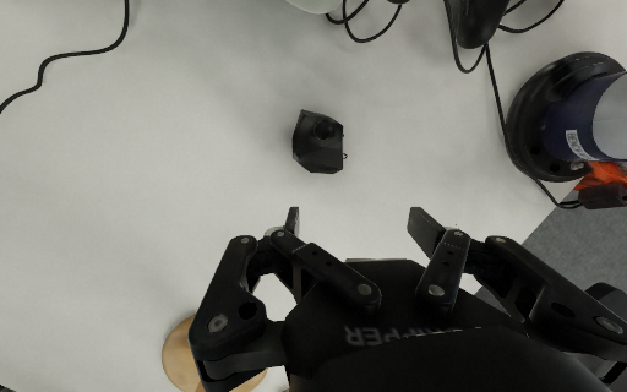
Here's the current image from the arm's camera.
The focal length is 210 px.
1. The small black block at pixel x=321, y=150 is how far from the camera?
(A) 42.9 cm (B) 22.5 cm
(B)
2. Which object has the greater depth, the point at x=21, y=150 or the point at x=33, y=300?
(A) the point at x=33, y=300 (B) the point at x=21, y=150
(A)
3. Is the point at x=567, y=363 located more distant from the camera compared to the point at x=244, y=207?
(A) Yes (B) No
(B)
